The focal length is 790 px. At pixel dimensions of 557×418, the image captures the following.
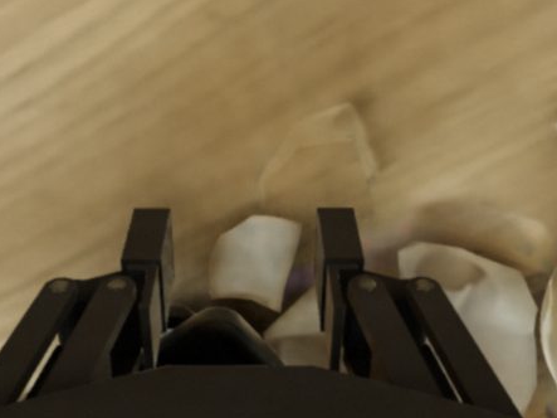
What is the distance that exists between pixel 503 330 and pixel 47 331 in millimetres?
115

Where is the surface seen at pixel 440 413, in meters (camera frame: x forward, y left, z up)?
(0.116, -0.023, -0.029)

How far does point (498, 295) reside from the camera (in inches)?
7.44

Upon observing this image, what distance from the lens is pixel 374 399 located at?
0.118m

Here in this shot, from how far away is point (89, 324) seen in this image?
0.136 meters

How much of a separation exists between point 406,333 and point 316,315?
2.41 inches

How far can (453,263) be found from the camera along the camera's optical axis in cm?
18.5

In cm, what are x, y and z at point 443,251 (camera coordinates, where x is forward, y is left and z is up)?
(18.4, -3.8, -1.0)

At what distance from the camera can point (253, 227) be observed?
0.186 m

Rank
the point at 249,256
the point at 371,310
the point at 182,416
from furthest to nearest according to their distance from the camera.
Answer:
the point at 249,256 → the point at 371,310 → the point at 182,416

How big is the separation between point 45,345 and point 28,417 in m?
0.021

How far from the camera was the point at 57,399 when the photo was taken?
116 millimetres

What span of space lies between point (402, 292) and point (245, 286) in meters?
0.051

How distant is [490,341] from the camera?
7.84 inches

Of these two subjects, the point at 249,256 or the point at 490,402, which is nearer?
the point at 490,402

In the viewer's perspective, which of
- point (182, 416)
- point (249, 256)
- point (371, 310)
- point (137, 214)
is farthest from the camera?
point (249, 256)

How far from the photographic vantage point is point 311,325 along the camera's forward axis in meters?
0.197

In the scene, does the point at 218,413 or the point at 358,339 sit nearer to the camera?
the point at 218,413

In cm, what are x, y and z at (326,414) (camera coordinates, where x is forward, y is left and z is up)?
(11.5, -0.7, -2.9)

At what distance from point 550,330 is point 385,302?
0.077 metres

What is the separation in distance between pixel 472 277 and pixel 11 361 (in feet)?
0.350

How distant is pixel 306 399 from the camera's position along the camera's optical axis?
0.386 feet
